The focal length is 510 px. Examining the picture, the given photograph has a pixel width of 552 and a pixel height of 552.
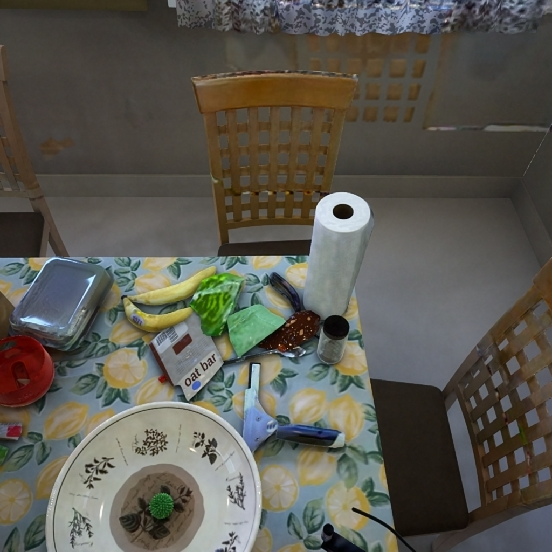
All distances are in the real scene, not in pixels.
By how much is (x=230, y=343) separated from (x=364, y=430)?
1.037 feet

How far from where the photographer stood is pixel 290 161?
145.9 centimetres

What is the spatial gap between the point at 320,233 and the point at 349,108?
1.910 ft

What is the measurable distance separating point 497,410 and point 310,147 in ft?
2.686

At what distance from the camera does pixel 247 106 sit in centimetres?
134.3

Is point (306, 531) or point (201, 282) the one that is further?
point (201, 282)

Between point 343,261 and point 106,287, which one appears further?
point 106,287

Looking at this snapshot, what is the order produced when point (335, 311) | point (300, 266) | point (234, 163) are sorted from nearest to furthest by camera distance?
point (335, 311)
point (300, 266)
point (234, 163)

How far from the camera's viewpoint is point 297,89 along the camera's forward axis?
4.376ft

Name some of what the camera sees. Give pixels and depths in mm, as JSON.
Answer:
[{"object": "chair", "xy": [415, 423], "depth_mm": 1281}, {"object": "paper towel roll", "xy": [337, 220], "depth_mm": 896}, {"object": "clear lidded food container", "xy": [77, 301], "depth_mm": 1029}, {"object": "red hollow cylinder", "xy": [35, 360], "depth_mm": 1002}, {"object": "oat bar packet", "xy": [185, 354], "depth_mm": 1027}, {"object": "squeegee", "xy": [255, 426], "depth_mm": 938}]

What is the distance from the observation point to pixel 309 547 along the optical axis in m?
0.836

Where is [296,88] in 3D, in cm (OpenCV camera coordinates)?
(5.3, -48.7, 133.3)

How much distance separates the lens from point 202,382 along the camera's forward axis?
99.4 centimetres

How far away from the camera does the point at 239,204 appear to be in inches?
60.60

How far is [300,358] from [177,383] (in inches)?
9.80

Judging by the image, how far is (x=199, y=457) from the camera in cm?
90.3

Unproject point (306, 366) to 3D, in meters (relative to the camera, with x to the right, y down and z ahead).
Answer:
(0.061, 0.182, 1.034)

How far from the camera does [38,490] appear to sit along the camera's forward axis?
874 mm
